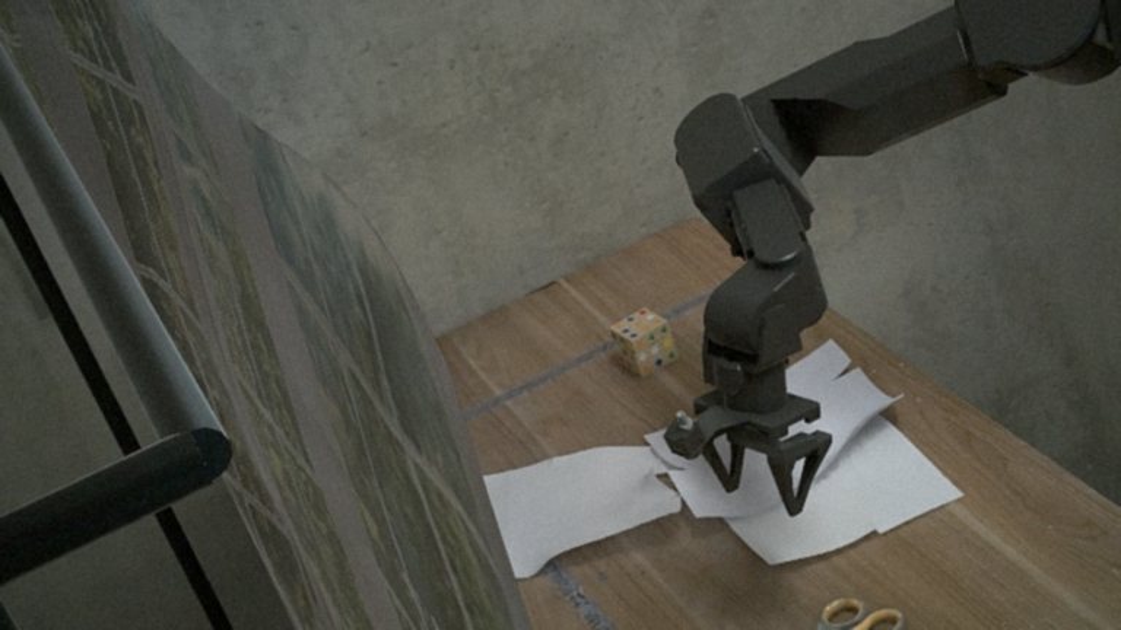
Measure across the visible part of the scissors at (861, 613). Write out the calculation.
Real size ≈ 7.6 cm
Endpoints: (820, 613), (901, 613)
Size in the image = 901 - 820 = 81 px
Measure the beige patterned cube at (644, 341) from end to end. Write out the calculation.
Real size ≈ 7.5 cm
Endpoints: (630, 316), (659, 368)
Size in the image = √((659 - 630)² + (368 - 316)²) = 60 px
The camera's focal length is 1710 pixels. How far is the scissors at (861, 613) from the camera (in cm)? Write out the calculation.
Distance = focal length · real size / size in the image = 1710 · 7.6 / 81 = 160.4 cm
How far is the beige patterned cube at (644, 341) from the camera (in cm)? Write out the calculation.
Distance = focal length · real size / size in the image = 1710 · 7.5 / 60 = 213.8 cm
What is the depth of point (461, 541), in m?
0.652
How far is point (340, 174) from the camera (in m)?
2.213
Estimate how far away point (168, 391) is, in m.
0.571
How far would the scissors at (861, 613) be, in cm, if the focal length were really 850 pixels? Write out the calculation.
Distance = focal length · real size / size in the image = 850 · 7.6 / 81 = 79.8 cm
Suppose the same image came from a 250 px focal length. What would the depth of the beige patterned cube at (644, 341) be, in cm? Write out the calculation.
Distance = focal length · real size / size in the image = 250 · 7.5 / 60 = 31.2 cm
